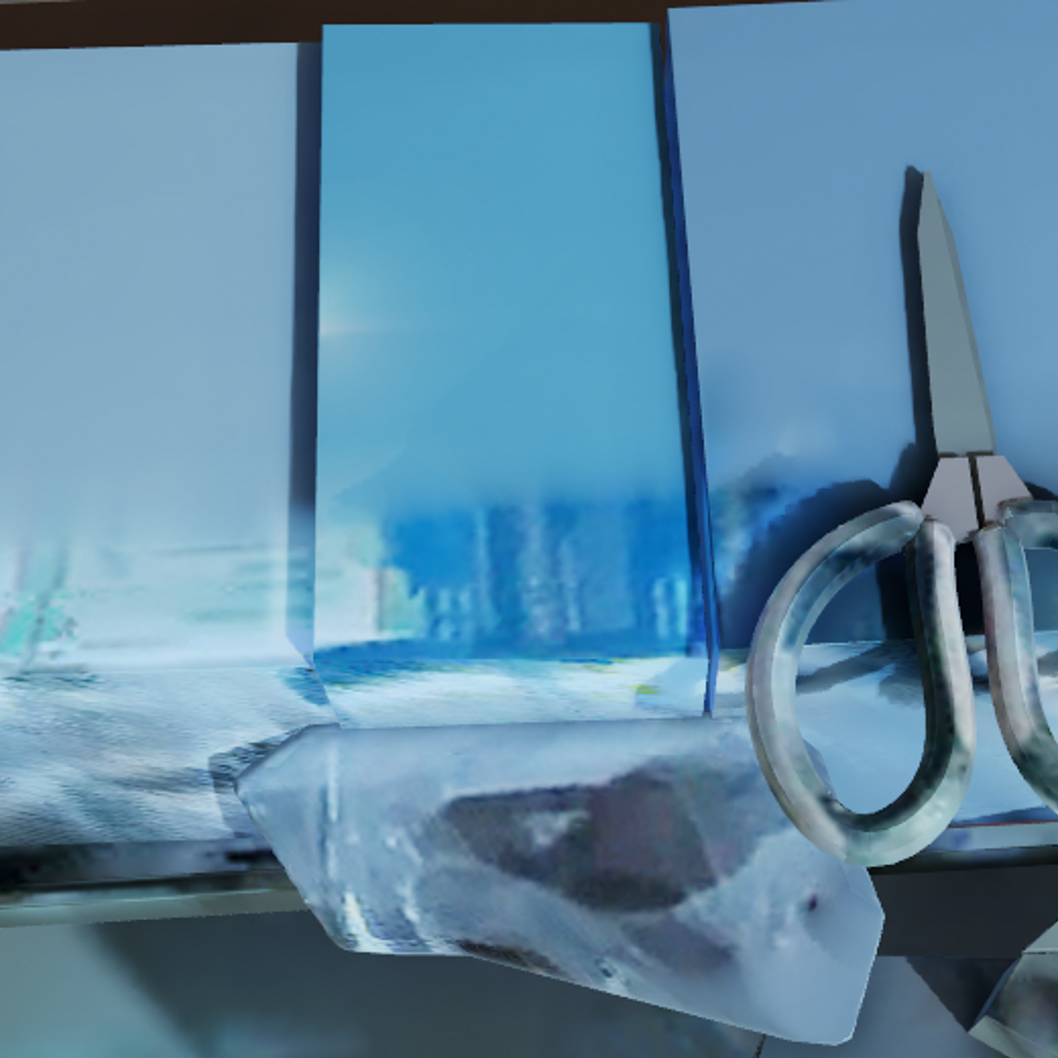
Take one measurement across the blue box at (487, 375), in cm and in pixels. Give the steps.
Real size ≈ 9.8 cm
Edges: (317, 376), (685, 374)
Size in pixels = sqrt((685 - 317)^2 + (376 - 374)^2) = 368 px
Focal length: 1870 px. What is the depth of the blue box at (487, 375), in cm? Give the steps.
Depth = focal length * real size / size in pixels = 1870 * 9.8 / 368 = 49.8 cm
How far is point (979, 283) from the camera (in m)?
0.503
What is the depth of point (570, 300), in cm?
50.9
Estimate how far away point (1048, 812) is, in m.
0.607
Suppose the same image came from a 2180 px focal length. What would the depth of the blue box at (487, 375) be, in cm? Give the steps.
Depth = focal length * real size / size in pixels = 2180 * 9.8 / 368 = 58.1 cm
